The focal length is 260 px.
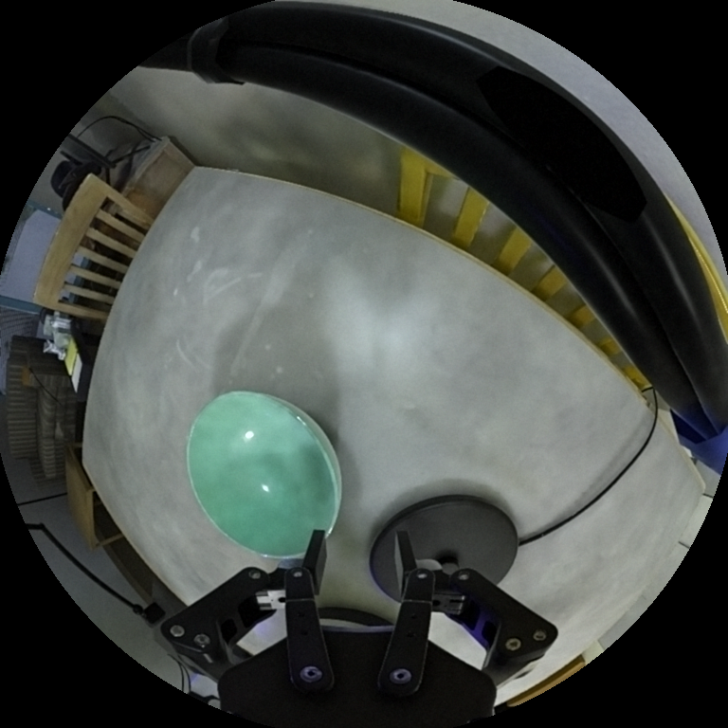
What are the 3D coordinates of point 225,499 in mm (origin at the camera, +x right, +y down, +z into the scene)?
(-140, 136, 209)

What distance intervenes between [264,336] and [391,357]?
0.134m

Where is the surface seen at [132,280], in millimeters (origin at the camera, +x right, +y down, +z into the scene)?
(-425, -154, 320)

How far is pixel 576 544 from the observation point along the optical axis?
0.184 metres

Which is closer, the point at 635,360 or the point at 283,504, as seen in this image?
the point at 635,360

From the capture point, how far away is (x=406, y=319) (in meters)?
0.238

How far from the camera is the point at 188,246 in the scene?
0.970 ft

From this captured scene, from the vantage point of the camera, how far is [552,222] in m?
0.011

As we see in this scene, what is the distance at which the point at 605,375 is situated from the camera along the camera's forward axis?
0.198 metres

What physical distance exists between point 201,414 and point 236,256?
0.200 metres

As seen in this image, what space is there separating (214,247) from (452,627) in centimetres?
60.7

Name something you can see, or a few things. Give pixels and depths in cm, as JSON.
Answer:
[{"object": "black power cord", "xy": [561, 524], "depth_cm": 18.6}, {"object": "wooden chair", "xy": [95, 318], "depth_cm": 51.1}, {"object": "mint green bowl", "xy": [272, 486], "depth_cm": 23.9}]

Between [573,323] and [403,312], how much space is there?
238 millimetres

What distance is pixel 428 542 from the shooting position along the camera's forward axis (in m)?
0.203

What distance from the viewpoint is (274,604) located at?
76 mm

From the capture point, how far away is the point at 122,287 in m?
0.326

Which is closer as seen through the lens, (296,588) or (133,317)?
(296,588)
